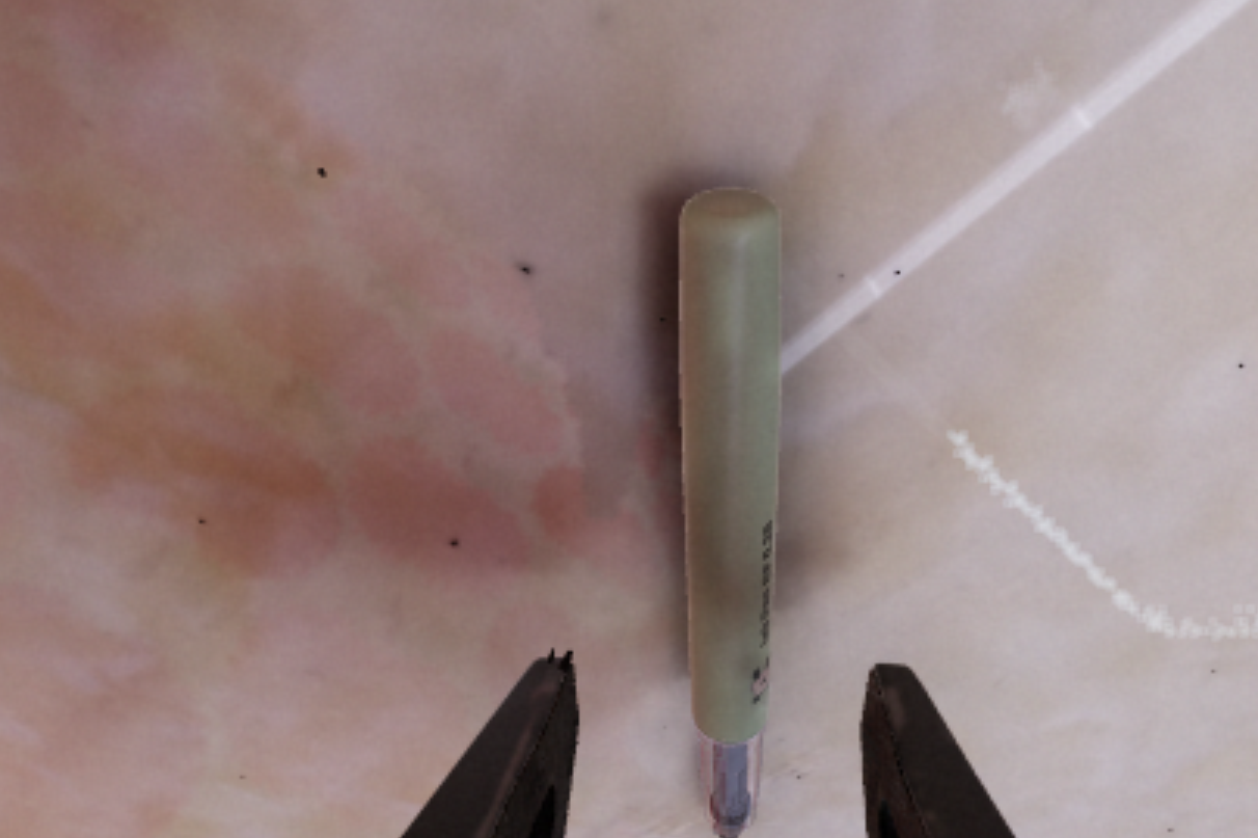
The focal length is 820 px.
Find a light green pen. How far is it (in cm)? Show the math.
Position in the image: (730, 671)
Edges: (685, 520), (775, 520)
Size in the image = 775 - 685 = 90 px
True size ~ 1.1 cm
Distance = focal length * true size / size in the image = 820 * 1.1 / 90 = 10.0 cm
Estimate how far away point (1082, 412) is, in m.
0.099
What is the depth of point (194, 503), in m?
0.110
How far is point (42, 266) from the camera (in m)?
0.090
